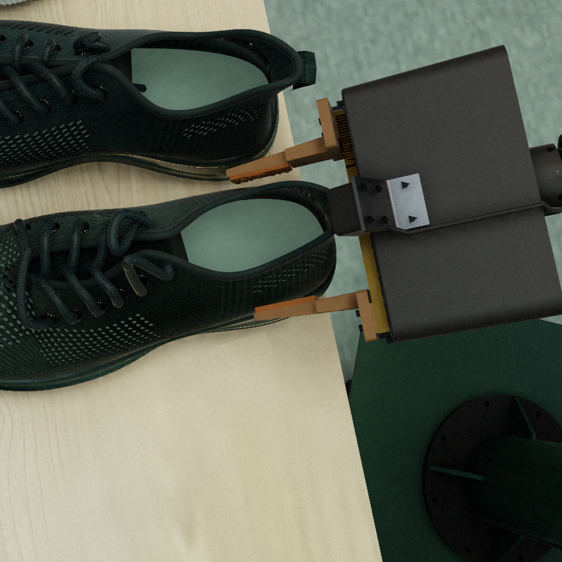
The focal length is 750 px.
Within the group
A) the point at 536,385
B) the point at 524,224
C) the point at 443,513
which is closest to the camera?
the point at 524,224

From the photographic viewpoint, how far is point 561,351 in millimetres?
1161

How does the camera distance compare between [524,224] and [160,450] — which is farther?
[160,450]

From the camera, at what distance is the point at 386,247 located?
38.9cm

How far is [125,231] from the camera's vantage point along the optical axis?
395 millimetres

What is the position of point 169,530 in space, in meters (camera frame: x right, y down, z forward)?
(-0.069, 0.155, 0.471)

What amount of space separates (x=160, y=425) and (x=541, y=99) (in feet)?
4.15

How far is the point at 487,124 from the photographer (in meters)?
0.38

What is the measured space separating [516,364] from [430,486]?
0.23 metres

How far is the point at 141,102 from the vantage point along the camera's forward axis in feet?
1.29

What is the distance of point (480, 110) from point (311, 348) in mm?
199

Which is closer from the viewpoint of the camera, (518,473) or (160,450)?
(160,450)

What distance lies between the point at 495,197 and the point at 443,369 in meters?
0.77

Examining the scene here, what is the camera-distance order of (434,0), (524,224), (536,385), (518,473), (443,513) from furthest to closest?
(434,0) > (536,385) > (443,513) > (518,473) > (524,224)

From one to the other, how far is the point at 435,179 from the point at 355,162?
4.9 centimetres

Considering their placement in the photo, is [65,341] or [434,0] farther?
[434,0]

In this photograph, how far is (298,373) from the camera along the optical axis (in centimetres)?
50.2

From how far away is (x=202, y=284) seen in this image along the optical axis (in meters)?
0.41

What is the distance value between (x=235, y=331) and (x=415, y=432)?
26.09 inches

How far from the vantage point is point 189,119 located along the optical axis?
0.41 m

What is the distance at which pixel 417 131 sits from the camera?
15.27 inches

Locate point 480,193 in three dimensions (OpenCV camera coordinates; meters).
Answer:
(0.102, -0.045, 0.380)

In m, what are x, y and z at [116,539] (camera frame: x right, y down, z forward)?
(-0.101, 0.158, 0.463)
